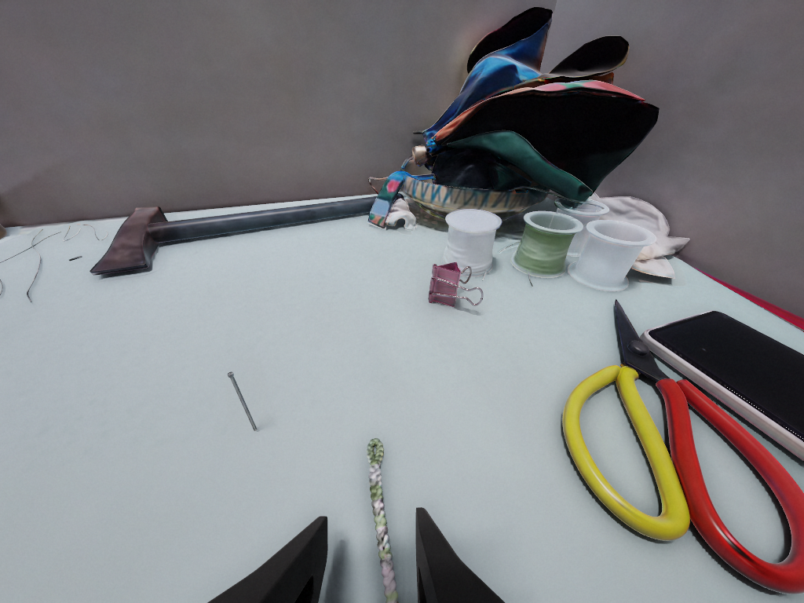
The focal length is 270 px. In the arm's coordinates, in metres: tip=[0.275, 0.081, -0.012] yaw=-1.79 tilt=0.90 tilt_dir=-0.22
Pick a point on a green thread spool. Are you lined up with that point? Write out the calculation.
Green thread spool: at (546, 259)
Where the gripper would land if lowered vertically: (375, 544)
Error right in the image ≈ 0.138 m
Error up in the image ≈ 0.189 m
Image right, in the arm's axes = (cos(yaw), sin(yaw)) = (cos(-1.79), sin(-1.79)) = (-0.217, -0.976)
Image up, in the arm's axes = (-sin(yaw), cos(yaw)) = (0.976, -0.217)
Move = error right · image right + error up · image up = 0.138 · (-0.217, -0.976) + 0.189 · (0.976, -0.217) = (0.155, -0.176) m
Goal = tip + move = (0.275, 0.081) + (0.155, -0.176) = (0.430, -0.095) m
Length of the move = √(0.155² + (-0.176)²) = 0.235 m
Lined up (within 0.02 m)? 0.235 ≥ 0.02, so no
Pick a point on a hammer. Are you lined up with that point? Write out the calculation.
Hammer: at (127, 250)
Where the gripper would land if lowered vertically: (375, 544)
Error right in the image ≈ -0.249 m
Error up in the image ≈ 0.206 m
Image right, in the arm's axes = (cos(yaw), sin(yaw)) = (cos(-1.79), sin(-1.79)) = (-0.217, -0.976)
Image up, in the arm's axes = (-sin(yaw), cos(yaw)) = (0.976, -0.217)
Move = error right · image right + error up · image up = -0.249 · (-0.217, -0.976) + 0.206 · (0.976, -0.217) = (0.255, 0.198) m
Goal = tip + move = (0.275, 0.081) + (0.255, 0.198) = (0.530, 0.279) m
Length of the move = √(0.255² + 0.198²) = 0.323 m
Lined up (within 0.02 m)? 0.323 ≥ 0.02, so no
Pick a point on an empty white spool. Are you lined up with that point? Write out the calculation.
Empty white spool: at (612, 244)
Where the gripper would land if lowered vertically: (375, 544)
Error right in the image ≈ 0.177 m
Error up in the image ≈ 0.174 m
Image right, in the arm's axes = (cos(yaw), sin(yaw)) = (cos(-1.79), sin(-1.79)) = (-0.217, -0.976)
Image up, in the arm's axes = (-sin(yaw), cos(yaw)) = (0.976, -0.217)
Move = error right · image right + error up · image up = 0.177 · (-0.217, -0.976) + 0.174 · (0.976, -0.217) = (0.131, -0.211) m
Goal = tip + move = (0.275, 0.081) + (0.131, -0.211) = (0.406, -0.130) m
Length of the move = √(0.131² + (-0.211)²) = 0.248 m
Lined up (within 0.02 m)? 0.248 ≥ 0.02, so no
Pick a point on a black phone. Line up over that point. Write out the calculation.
Black phone: at (723, 350)
Where the gripper would land if lowered vertically: (375, 544)
Error right in the image ≈ 0.210 m
Error up in the image ≈ 0.089 m
Image right, in the arm's axes = (cos(yaw), sin(yaw)) = (cos(-1.79), sin(-1.79)) = (-0.217, -0.976)
Image up, in the arm's axes = (-sin(yaw), cos(yaw)) = (0.976, -0.217)
Move = error right · image right + error up · image up = 0.210 · (-0.217, -0.976) + 0.089 · (0.976, -0.217) = (0.041, -0.224) m
Goal = tip + move = (0.275, 0.081) + (0.041, -0.224) = (0.316, -0.143) m
Length of the move = √(0.041² + (-0.224)²) = 0.228 m
Lined up already (within 0.02 m)? 0.228 ≥ 0.02, so no
